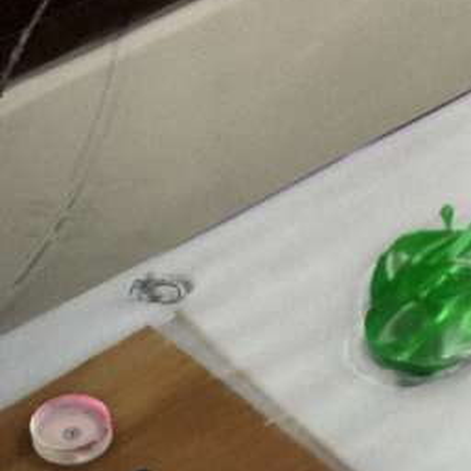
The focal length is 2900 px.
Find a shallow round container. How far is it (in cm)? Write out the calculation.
Location: (68, 438)
Opposite edges: (31, 436), (110, 423)
Apparent size = sqrt((110 - 31)^2 + (436 - 423)^2) = 80 px
Physical size: about 5.4 cm
Distance = focal length * physical size / apparent size = 2900 * 5.4 / 80 = 195.8 cm
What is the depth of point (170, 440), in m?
1.907
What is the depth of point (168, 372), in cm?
195.8
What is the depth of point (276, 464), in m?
1.890
